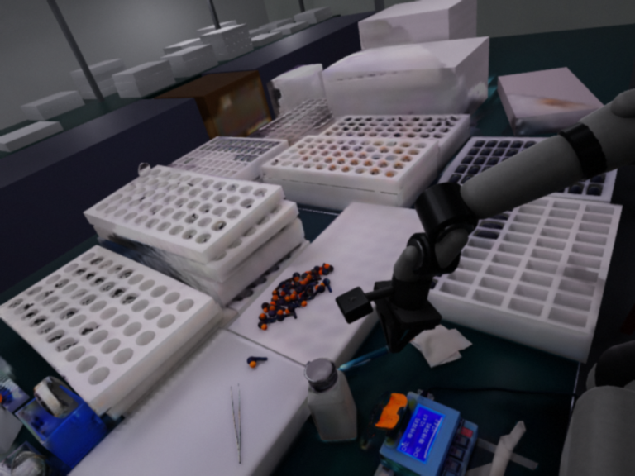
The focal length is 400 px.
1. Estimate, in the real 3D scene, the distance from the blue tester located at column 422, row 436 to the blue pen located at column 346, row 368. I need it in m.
~0.146 m
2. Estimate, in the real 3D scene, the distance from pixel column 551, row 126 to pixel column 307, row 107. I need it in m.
~1.011 m
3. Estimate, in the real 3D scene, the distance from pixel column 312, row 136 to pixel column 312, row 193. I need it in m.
~0.289 m
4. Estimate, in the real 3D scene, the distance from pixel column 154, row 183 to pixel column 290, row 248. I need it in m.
~0.466 m
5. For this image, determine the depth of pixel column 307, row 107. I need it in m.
~1.851 m
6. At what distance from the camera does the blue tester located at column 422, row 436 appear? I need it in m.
~0.544 m
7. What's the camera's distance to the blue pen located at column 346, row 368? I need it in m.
~0.634 m
